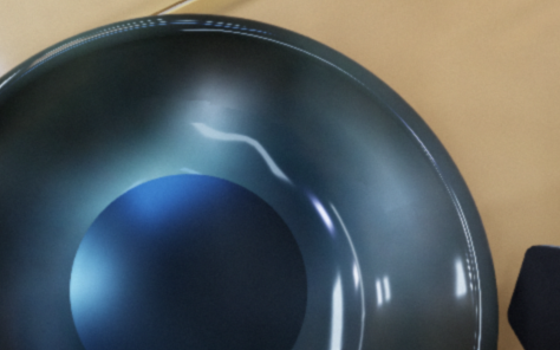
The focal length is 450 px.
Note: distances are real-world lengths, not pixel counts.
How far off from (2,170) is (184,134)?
3.4 centimetres

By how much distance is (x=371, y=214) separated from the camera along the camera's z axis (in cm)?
8.8

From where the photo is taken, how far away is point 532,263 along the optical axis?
0.079 m

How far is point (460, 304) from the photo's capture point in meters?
0.077

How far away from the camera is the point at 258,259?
0.087m

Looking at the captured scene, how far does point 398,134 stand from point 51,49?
59 millimetres

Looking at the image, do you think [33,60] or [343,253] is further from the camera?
[343,253]

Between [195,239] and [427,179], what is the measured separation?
4.2 cm

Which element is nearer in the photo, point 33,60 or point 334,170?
point 33,60

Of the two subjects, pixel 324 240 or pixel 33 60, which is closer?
pixel 33 60

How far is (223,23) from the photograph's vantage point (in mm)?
77

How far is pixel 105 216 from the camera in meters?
0.082

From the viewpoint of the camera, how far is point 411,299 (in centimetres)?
8.2

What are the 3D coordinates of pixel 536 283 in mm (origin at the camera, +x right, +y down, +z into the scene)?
(38, 17, 78)

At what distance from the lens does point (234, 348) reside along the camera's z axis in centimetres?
8.2

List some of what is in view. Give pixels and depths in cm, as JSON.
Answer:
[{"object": "dark glossy bowl", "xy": [137, 263], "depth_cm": 8.1}]

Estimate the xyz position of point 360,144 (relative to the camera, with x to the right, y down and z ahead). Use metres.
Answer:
(0.013, -0.005, 0.085)
